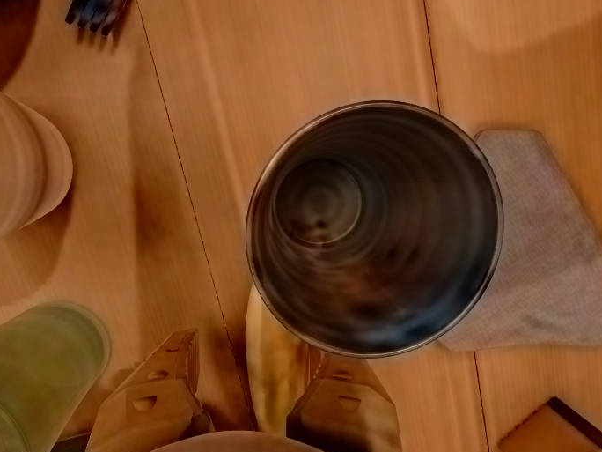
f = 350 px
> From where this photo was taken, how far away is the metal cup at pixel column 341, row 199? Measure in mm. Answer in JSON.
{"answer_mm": 197}
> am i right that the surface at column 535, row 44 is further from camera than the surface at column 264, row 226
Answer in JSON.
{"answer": true}
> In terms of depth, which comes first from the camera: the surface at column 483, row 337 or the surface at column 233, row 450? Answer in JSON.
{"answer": "surface at column 233, row 450"}
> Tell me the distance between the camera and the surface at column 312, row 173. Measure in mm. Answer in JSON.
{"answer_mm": 192}
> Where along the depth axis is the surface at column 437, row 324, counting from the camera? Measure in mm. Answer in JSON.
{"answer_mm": 111}
